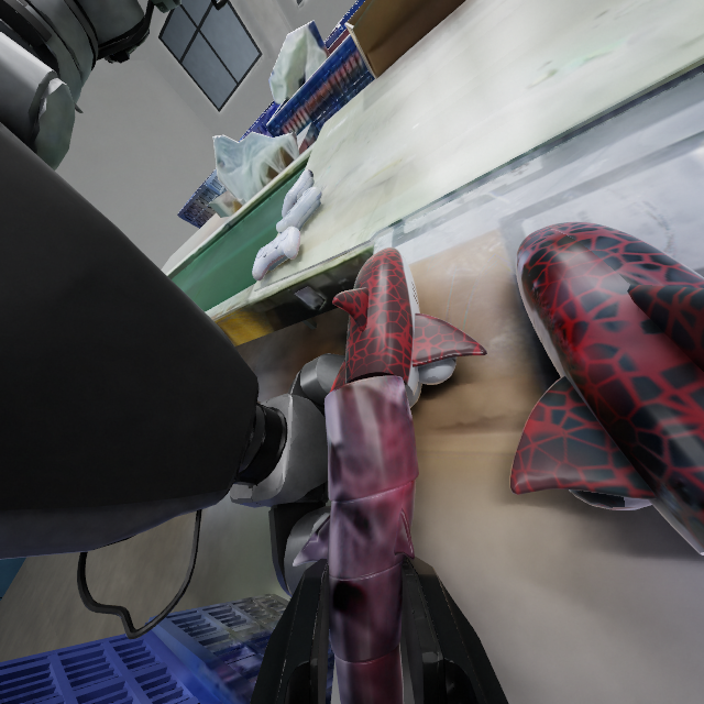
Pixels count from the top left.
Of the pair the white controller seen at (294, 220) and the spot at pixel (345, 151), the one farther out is the spot at pixel (345, 151).
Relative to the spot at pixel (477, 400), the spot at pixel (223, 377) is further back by 6.0 cm.
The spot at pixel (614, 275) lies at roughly 9.8 cm from the camera.
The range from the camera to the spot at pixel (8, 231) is 11.1 cm.
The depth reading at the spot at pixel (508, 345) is 16.2 cm.
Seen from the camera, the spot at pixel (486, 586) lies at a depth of 11.6 cm.
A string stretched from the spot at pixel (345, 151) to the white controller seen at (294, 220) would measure 26.8 cm.
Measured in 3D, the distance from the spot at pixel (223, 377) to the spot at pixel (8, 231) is 13.8 cm.
